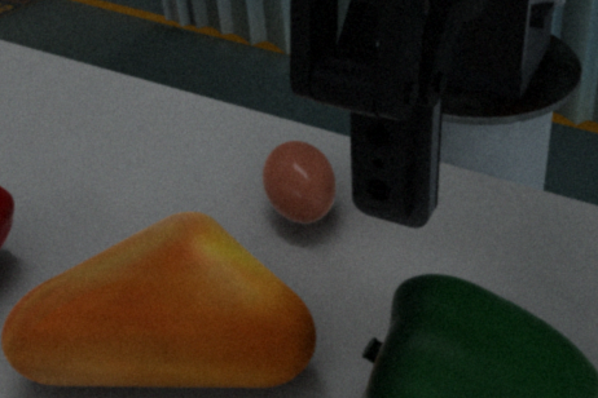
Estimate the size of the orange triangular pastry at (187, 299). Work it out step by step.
Actual size ≈ 12.3 cm
Opposite edges: (20, 299), (301, 299)
Apparent size = 301 - 20 = 281 px
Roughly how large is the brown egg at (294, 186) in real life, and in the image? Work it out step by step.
Actual size ≈ 4.2 cm
Opposite edges: (273, 207), (325, 156)
Apparent size = sqrt((325 - 273)^2 + (207 - 156)^2) = 73 px
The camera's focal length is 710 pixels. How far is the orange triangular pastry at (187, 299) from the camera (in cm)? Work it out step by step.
Depth = focal length * actual size / apparent size = 710 * 12.3 / 281 = 31.1 cm
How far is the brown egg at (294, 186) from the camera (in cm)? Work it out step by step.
Depth = focal length * actual size / apparent size = 710 * 4.2 / 73 = 40.8 cm
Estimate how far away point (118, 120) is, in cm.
53.2
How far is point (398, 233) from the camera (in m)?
0.422
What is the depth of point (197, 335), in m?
0.302
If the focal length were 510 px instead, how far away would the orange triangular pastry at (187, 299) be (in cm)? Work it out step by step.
Depth = focal length * actual size / apparent size = 510 * 12.3 / 281 = 22.3 cm
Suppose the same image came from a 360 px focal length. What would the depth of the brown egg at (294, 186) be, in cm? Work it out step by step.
Depth = focal length * actual size / apparent size = 360 * 4.2 / 73 = 20.7 cm
